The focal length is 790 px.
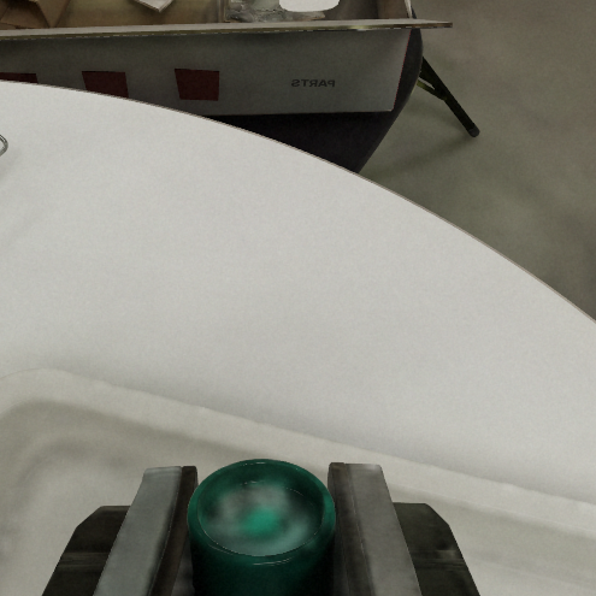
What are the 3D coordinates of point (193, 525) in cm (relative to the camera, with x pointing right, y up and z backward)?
(-1.1, -2.4, -8.4)

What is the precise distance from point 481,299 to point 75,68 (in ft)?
1.350

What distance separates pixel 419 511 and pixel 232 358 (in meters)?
0.241

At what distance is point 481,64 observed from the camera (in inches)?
53.27

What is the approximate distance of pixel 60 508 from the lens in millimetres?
299

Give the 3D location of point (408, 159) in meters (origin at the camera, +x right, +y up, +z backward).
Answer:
(0.176, 0.219, -1.266)

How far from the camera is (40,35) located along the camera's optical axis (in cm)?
46.0

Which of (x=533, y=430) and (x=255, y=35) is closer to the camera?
(x=533, y=430)

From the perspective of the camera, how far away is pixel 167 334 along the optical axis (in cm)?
33.7

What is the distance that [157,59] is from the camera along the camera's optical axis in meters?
0.615

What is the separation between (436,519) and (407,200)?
287 millimetres

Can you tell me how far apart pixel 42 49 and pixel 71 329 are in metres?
0.342

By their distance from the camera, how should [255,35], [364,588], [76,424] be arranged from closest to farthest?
[364,588] → [76,424] → [255,35]

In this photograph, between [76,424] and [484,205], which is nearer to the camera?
[76,424]

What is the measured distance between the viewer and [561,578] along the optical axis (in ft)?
0.963

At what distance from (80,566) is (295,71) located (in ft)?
1.941

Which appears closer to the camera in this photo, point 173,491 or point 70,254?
point 173,491

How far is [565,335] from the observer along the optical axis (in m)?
0.342

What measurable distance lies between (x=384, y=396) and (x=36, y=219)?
176 mm

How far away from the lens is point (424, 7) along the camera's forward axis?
1.405 metres

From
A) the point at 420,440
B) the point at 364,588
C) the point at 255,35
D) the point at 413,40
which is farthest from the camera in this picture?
the point at 413,40

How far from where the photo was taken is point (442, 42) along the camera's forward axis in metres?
1.371

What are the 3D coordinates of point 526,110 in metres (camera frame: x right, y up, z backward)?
(0.375, 0.308, -1.314)
